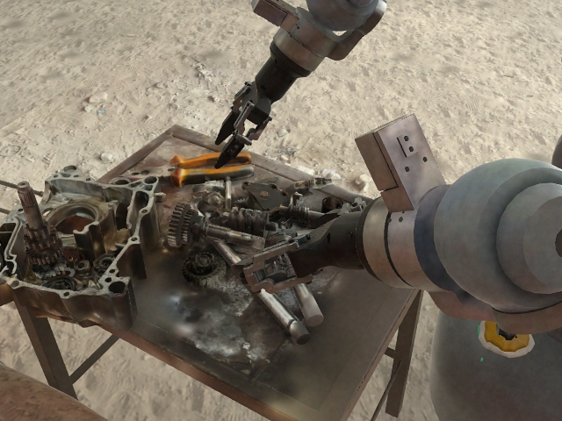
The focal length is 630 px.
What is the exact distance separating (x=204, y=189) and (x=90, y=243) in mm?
202

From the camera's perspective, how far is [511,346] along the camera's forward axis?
783mm

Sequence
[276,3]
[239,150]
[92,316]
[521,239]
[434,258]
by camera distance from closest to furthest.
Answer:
[521,239] < [434,258] < [92,316] < [276,3] < [239,150]

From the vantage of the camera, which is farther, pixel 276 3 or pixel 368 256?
pixel 276 3

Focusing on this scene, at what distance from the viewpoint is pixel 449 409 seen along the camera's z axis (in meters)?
1.035

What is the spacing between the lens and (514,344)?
0.787 metres

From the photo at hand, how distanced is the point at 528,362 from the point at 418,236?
63.4 cm

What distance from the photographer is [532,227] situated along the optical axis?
34.5 cm

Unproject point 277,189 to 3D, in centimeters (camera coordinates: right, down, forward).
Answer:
(-0.5, -3.0, 92.5)

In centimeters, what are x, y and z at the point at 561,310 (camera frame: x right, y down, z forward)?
(16.9, 6.0, 37.6)

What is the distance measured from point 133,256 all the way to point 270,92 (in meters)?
0.299

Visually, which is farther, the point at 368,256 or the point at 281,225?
the point at 281,225

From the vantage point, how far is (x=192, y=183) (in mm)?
957

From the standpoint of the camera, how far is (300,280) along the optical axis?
0.537 metres

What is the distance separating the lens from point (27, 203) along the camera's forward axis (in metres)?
0.726

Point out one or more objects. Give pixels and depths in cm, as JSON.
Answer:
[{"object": "long steel bar", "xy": [284, 317], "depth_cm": 73.8}, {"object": "silver crankcase", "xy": [99, 271], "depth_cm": 79.4}, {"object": "dark gear", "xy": [204, 262], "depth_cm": 82.0}, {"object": "steel gear shaft", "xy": [198, 228], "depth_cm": 82.5}]

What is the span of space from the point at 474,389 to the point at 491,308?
2.006 ft

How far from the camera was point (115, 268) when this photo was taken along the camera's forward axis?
0.732 meters
